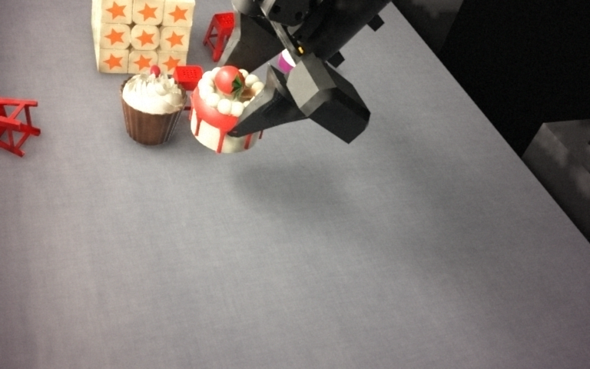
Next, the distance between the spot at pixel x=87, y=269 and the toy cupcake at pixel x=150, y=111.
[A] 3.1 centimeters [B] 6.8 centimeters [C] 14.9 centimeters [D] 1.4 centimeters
C
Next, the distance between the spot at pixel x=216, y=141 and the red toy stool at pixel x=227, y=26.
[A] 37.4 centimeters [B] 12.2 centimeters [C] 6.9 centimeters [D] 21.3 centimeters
D
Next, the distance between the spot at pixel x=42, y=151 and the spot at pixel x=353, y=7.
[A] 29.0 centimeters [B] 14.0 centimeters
A
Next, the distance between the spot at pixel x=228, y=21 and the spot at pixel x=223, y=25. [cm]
1.0 centimeters
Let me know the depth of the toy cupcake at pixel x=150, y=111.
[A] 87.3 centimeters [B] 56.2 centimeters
B
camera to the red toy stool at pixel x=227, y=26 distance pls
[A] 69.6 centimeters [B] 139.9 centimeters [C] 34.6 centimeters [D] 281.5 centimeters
A
